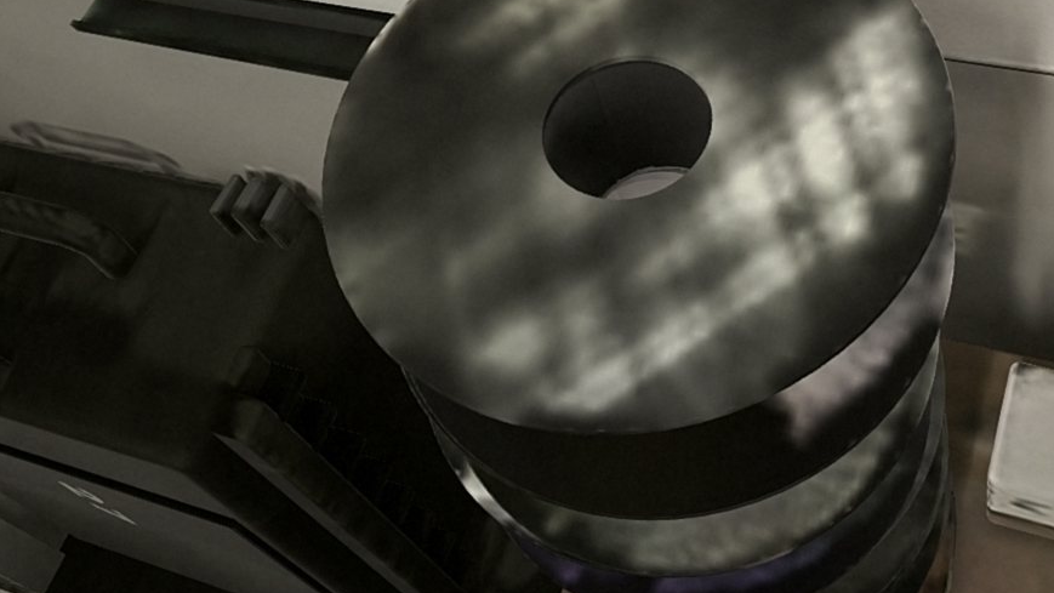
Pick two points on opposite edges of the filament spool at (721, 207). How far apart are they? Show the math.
Real size ≈ 19.1 cm
Edges: (321, 199), (951, 212)
Size in the image = sqrt((951 - 321)^2 + (212 - 199)^2) = 630 px
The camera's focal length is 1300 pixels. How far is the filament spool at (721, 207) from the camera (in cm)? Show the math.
Distance = focal length * real size / size in the image = 1300 * 19.1 / 630 = 39.4 cm
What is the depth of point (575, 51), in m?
0.425
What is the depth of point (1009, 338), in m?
0.906
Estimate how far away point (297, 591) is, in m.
1.282
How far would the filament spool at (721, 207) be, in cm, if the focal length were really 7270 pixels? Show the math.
Distance = focal length * real size / size in the image = 7270 * 19.1 / 630 = 220.4 cm
